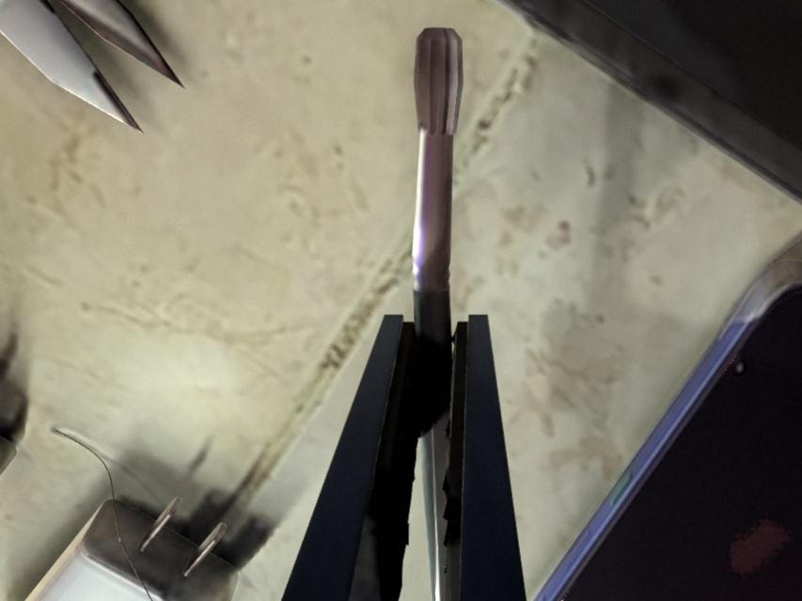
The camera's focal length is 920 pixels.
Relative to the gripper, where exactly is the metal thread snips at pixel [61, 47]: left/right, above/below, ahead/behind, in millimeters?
The move is 75 mm left, 58 mm up and 31 mm forward.
